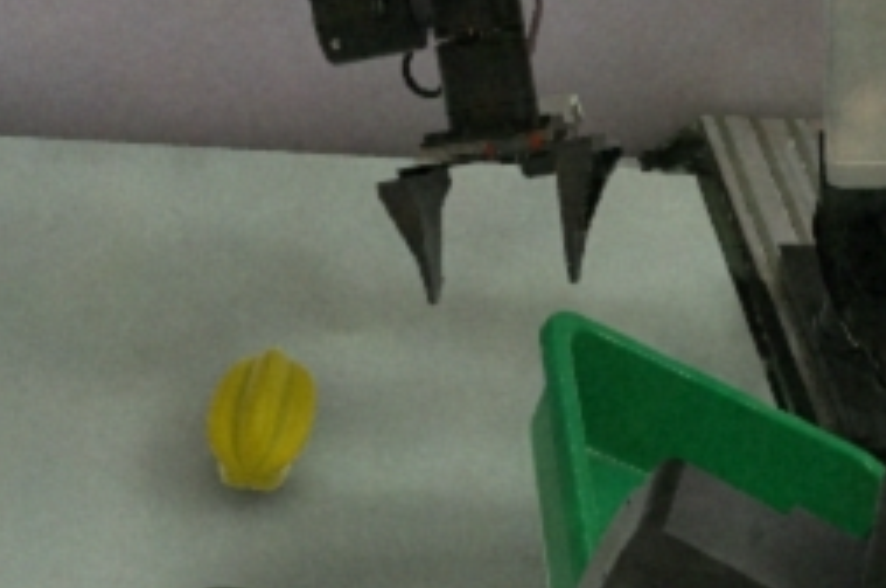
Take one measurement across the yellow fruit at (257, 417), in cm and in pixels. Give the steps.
Actual span ≈ 6.2 cm
Edge pixels: (212, 402), (307, 434)
Span in pixels = √((307 - 212)² + (434 - 402)²) = 100 px
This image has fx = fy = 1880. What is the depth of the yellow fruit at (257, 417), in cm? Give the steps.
Depth = focal length · actual span / span in pixels = 1880 · 6.2 / 100 = 116.6 cm
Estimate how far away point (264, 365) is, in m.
1.142
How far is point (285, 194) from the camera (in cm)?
138.4
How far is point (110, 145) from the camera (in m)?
1.413
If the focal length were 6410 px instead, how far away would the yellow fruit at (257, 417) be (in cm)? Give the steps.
Depth = focal length · actual span / span in pixels = 6410 · 6.2 / 100 = 397.4 cm
